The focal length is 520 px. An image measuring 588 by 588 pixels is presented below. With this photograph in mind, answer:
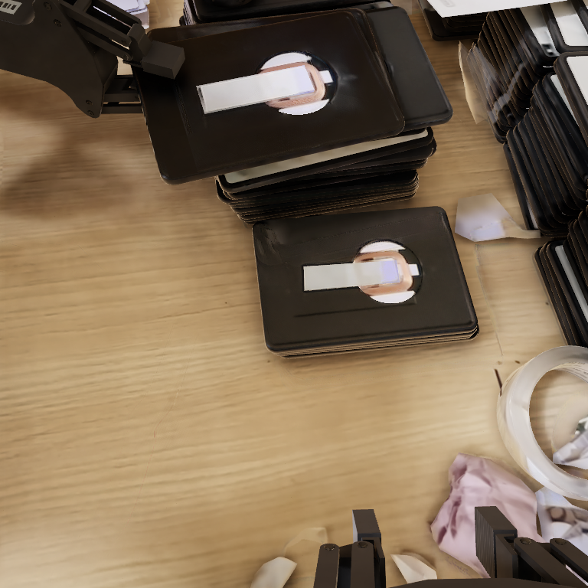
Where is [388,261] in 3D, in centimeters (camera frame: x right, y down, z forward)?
(7.0, -2.4, 38.6)

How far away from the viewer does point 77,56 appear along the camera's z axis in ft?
1.031

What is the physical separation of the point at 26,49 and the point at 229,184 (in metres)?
0.148

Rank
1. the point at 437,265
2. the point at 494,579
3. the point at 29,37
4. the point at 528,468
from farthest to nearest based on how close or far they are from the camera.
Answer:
the point at 437,265, the point at 528,468, the point at 29,37, the point at 494,579

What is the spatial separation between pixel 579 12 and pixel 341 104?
0.783 ft

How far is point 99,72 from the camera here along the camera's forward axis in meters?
0.323

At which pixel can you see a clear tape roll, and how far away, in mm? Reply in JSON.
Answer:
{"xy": [522, 452], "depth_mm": 342}

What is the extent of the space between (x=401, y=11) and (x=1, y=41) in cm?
26.5

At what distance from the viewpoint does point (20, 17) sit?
1.009 ft

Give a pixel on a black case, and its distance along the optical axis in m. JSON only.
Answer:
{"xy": [351, 266], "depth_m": 0.382}

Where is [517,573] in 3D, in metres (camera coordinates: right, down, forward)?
(0.068, 0.085, 0.159)

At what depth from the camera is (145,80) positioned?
0.318m

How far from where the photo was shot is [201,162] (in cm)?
29.9

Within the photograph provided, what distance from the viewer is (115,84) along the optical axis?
1.131 ft

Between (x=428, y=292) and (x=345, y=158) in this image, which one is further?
(x=428, y=292)

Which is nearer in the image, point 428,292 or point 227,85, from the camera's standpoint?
point 227,85

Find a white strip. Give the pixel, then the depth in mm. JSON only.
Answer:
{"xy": [211, 96], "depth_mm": 315}

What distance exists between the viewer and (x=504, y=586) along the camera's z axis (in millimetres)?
135

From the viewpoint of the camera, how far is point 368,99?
32.4 cm

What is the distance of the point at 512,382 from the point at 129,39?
0.328 metres
